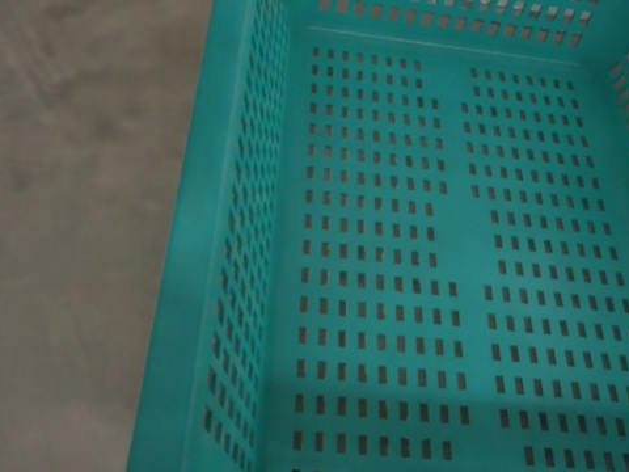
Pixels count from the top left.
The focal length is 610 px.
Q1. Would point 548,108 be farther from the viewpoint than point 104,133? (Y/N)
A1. Y

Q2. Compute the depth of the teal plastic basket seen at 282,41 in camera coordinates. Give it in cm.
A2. 32.8 cm

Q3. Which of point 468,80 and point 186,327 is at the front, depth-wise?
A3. point 186,327

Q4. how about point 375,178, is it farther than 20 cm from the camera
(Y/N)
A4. Y

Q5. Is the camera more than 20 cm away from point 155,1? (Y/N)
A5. Y

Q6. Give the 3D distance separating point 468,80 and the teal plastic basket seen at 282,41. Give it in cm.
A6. 12.1 cm

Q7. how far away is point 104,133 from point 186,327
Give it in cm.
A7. 19.5 cm

